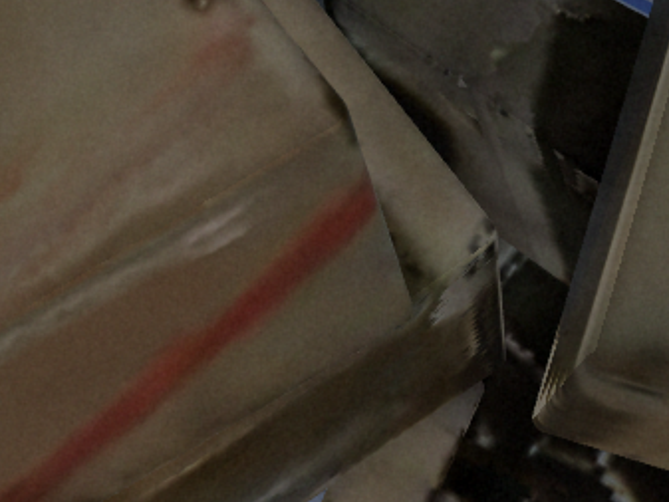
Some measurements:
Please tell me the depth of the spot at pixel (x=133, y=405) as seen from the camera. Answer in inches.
About 7.6 inches.
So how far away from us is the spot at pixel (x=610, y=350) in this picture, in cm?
About 18.1 centimetres.
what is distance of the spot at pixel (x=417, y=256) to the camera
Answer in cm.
About 23.5 centimetres.
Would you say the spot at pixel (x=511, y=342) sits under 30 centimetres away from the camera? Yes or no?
No.
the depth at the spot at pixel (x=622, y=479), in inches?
About 17.4 inches.
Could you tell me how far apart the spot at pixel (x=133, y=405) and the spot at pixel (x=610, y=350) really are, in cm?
About 7.0 centimetres.
